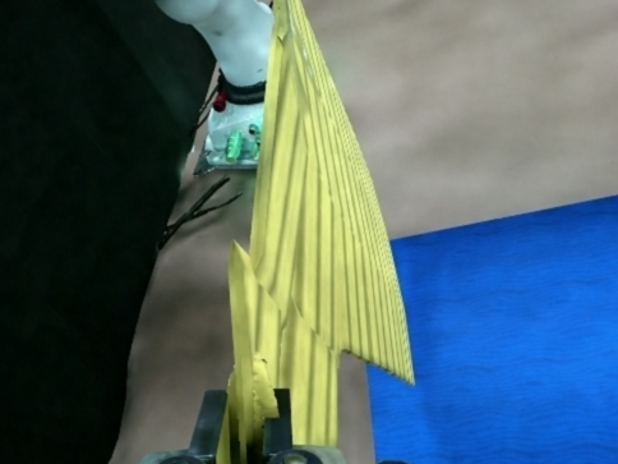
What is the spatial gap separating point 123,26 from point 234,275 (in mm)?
901

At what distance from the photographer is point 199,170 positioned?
38.98 inches

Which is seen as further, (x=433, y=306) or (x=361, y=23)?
(x=361, y=23)

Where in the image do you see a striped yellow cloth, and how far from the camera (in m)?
(309, 191), 0.233 m

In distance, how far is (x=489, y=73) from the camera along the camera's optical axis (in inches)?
36.80

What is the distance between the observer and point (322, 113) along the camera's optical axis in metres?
0.321

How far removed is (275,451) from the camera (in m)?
0.120

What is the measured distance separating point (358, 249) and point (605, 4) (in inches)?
34.31

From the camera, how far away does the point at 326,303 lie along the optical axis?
24.2 centimetres

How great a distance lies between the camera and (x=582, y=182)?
0.748 meters

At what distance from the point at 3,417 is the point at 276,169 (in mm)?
556

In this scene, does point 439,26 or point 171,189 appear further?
point 439,26

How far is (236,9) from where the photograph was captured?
29.02 inches

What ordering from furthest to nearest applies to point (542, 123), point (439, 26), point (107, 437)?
1. point (439, 26)
2. point (542, 123)
3. point (107, 437)

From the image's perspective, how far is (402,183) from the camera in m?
0.843

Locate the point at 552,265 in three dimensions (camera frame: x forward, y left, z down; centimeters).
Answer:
(58.0, -25.3, 3.5)

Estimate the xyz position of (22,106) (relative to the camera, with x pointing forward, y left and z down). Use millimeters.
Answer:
(655, 361, -158)

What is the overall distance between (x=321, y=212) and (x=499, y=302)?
38.3 centimetres
